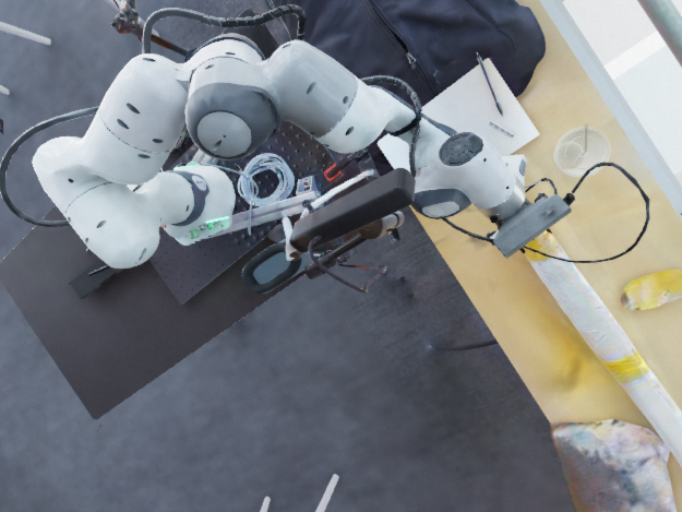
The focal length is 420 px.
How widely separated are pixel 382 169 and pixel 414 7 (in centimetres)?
35.0

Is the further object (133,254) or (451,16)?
(451,16)

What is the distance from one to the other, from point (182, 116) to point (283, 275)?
472 millimetres

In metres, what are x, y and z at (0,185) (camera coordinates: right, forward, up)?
(-0.530, 0.677, 0.110)

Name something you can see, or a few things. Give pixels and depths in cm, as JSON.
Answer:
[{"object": "flat white rectangular sheet", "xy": [478, 102], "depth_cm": 92.2}, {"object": "long roll", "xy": [611, 343], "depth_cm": 88.4}, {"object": "yellow tapered scrap", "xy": [662, 293], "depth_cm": 87.8}, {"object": "grey cable coil", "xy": [250, 199], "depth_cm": 105.8}]

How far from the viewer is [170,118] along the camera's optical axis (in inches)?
23.47

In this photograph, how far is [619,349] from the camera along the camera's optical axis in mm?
883

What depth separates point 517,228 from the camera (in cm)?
74.9

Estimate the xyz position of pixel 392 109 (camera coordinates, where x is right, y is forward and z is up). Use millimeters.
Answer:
(84, 688, 238)

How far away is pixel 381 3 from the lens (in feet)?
3.074

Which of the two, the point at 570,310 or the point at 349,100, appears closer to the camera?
the point at 349,100

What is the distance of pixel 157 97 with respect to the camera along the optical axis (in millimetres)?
569

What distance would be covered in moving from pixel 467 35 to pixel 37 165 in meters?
0.853

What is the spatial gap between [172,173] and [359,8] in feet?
1.799

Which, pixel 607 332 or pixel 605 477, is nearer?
pixel 607 332

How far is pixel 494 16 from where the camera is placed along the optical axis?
0.868m

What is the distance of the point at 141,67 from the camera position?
1.843 ft

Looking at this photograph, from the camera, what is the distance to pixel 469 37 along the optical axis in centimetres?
89.6
